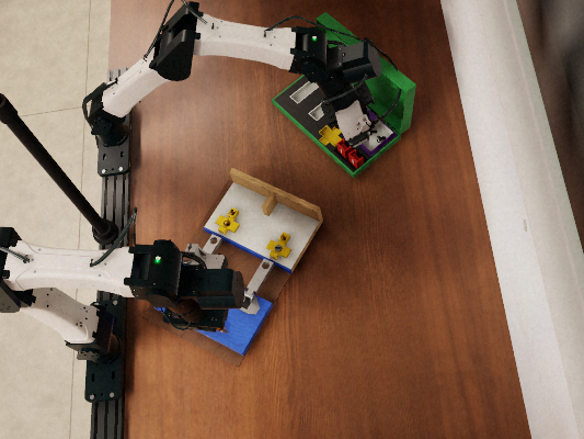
Q: Give the depth of the hinge located at (x=262, y=273) relative to the camera. Give it in feet. Roughly is fine. Answer in a sentence.
A: Its depth is about 5 feet.
Q: Could you figure out which of the yellow cross-shaped block located at (x=271, y=246) and the spot at (x=514, y=147) is farther away? Answer in a sentence.
A: The more distant is the yellow cross-shaped block located at (x=271, y=246).
Q: how far is it the yellow cross-shaped block located at (x=271, y=246) to the spot at (x=295, y=406)
Give it in feet. Roughly is fine. Tell me briefly.
A: 1 foot or so.
Q: Estimate how far the spot at (x=514, y=147) lies from the spot at (x=307, y=85) in the physical scene. Give it in feet. Roughly is fine. Tell me briefly.
A: Close to 2 feet.
Q: Estimate the camera's range to the spot at (x=277, y=435). Give it in feet. Roughly is fine. Tell me briefly.
A: Maybe 5 feet.
Q: Report the depth value at the spot at (x=295, y=406). Give it in feet. Roughly is fine. Tell me briefly.
A: Roughly 5 feet from the viewpoint.
Q: the depth at the spot at (x=307, y=85)? Give it in feet. Roughly is fine. Tell me briefly.
A: Maybe 6 feet.
